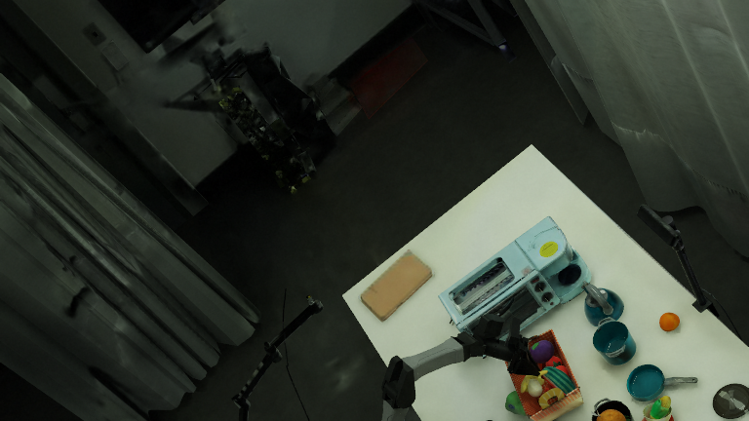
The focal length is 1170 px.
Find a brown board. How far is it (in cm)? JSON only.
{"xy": [382, 295], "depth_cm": 428.8}
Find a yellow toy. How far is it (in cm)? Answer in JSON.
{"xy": [534, 388], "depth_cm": 351.5}
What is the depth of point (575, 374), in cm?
362.4
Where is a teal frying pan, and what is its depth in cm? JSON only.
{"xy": [643, 383], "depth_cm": 347.2}
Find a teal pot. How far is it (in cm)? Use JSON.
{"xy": [622, 344], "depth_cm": 360.1}
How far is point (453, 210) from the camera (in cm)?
440.5
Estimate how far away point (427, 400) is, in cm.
387.3
